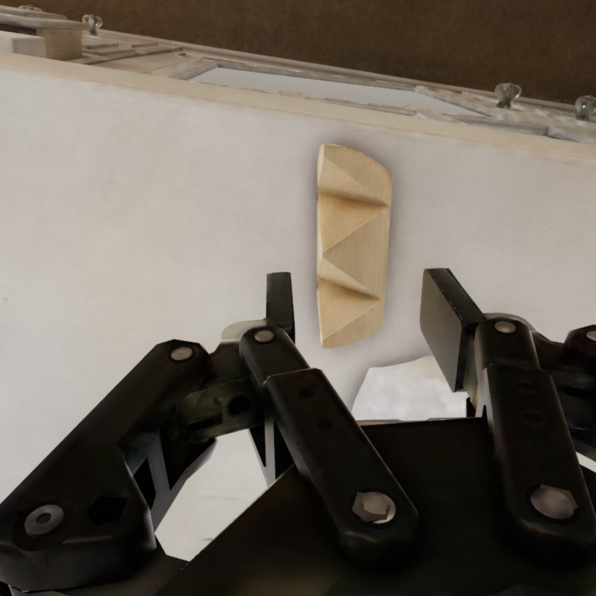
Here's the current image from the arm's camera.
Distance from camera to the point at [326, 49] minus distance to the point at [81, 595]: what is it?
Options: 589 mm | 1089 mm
1089 mm
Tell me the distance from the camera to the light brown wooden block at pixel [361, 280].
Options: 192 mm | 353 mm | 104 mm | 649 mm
192 mm
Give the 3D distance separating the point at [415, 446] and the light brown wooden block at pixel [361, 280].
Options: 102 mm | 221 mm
102 mm
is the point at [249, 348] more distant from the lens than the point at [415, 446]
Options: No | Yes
Yes
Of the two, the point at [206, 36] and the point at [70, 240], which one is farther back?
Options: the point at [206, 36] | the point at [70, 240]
the point at [206, 36]
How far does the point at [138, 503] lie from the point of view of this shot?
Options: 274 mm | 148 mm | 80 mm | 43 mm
80 mm
